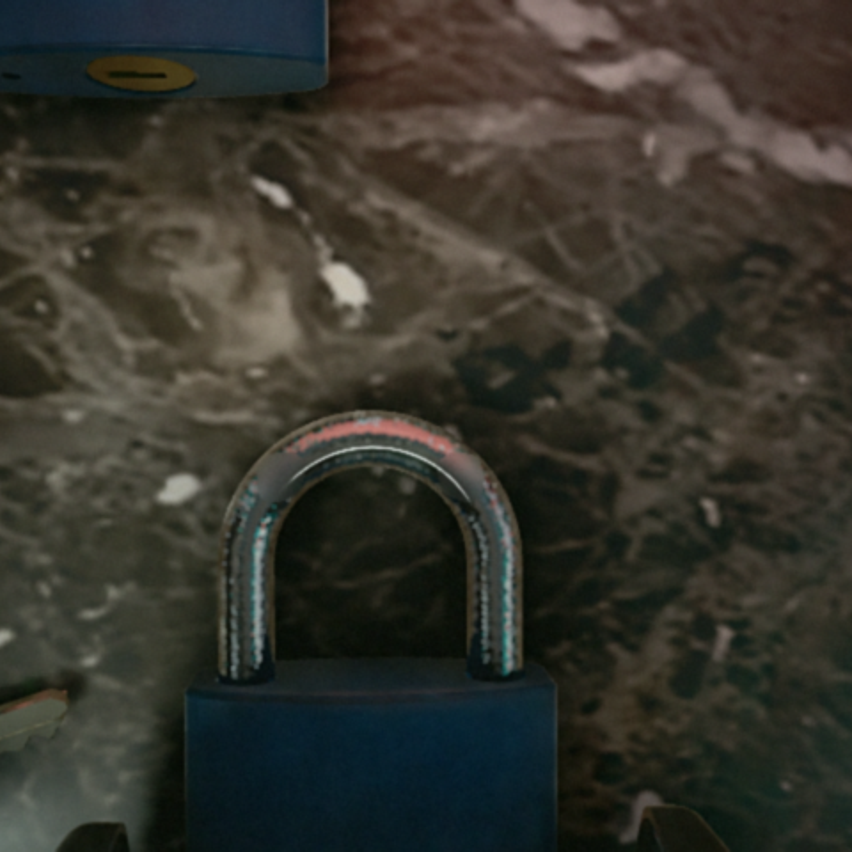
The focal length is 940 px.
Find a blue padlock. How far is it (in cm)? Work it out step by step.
Pixel: (334, 744)
Edge pixels: (218, 631), (521, 631)
Apparent span = 521 - 218 = 303 px
True span ≈ 3.1 cm
Depth = focal length × true span / apparent span = 940 × 3.1 / 303 = 9.6 cm
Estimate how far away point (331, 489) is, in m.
0.105
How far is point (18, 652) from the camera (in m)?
0.104
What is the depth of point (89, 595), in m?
0.104
